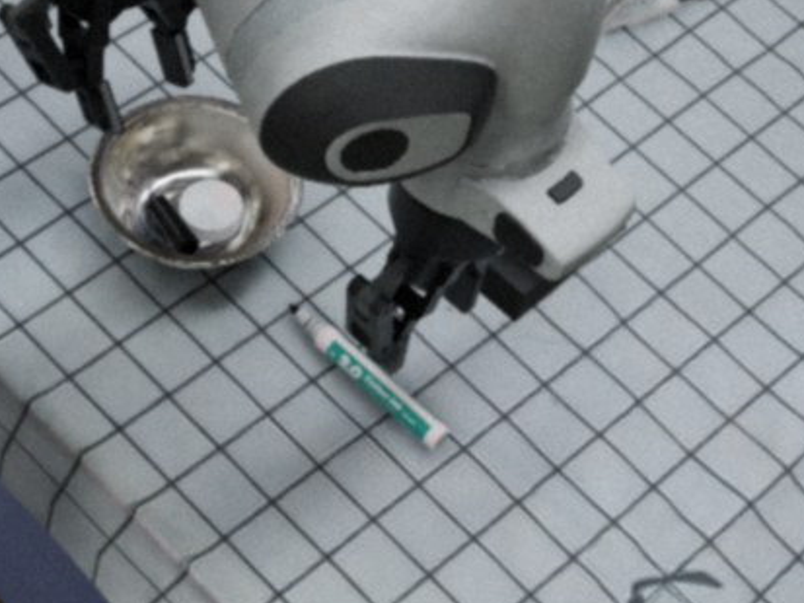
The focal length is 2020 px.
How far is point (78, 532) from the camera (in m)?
1.24
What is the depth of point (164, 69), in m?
1.25
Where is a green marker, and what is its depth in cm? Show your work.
Pixel: (365, 374)
Edge pixels: (289, 303), (443, 442)
Span in pixels = √((443 − 289)² + (442 − 303)²) = 207 px
Actual span ≈ 13.5 cm
Depth = focal length × actual span ÷ span in pixels = 2020 × 13.5 ÷ 207 = 131.7 cm
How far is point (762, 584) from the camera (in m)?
1.23
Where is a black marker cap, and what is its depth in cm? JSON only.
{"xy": [172, 228], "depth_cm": 128.1}
